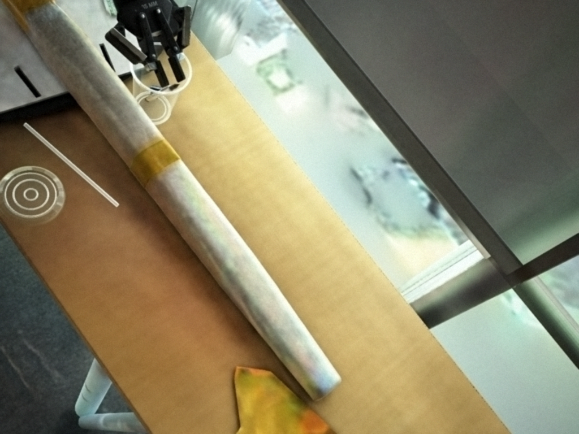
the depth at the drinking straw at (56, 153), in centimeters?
102.8 cm.

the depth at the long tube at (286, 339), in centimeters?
98.1 cm.

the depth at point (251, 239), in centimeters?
107.8 cm.

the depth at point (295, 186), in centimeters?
114.3 cm.

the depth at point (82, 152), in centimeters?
104.7 cm.

